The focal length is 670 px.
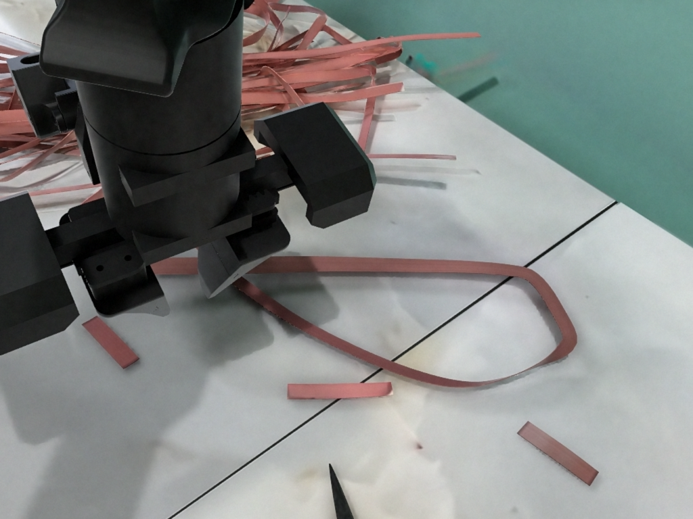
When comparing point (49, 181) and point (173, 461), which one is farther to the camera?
point (49, 181)

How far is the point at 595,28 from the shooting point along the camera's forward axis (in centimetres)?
60.9

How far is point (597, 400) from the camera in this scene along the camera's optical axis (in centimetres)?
41.7

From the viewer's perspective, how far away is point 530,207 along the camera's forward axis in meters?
0.542

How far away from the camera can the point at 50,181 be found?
0.501 m

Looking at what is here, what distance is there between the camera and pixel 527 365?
1.411ft

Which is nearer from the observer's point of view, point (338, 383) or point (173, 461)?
point (173, 461)

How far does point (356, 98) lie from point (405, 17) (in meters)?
0.252

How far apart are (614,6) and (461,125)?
6.48 inches

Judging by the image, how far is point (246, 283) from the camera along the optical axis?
1.463ft

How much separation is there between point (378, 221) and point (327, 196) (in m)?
0.203

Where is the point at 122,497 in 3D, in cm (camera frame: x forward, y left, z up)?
(34.2, 11.5, -12.1)

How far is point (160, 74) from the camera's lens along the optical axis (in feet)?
0.585

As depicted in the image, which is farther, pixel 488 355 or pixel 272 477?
pixel 488 355

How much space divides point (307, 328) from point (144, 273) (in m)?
0.150

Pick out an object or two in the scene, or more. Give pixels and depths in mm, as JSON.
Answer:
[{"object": "black scissors", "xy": [341, 501], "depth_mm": 349}, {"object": "long pinkish-red strip", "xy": [293, 266], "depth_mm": 456}]

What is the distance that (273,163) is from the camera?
31.6 centimetres

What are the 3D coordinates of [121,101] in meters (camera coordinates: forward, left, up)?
(0.211, 0.071, 0.050)
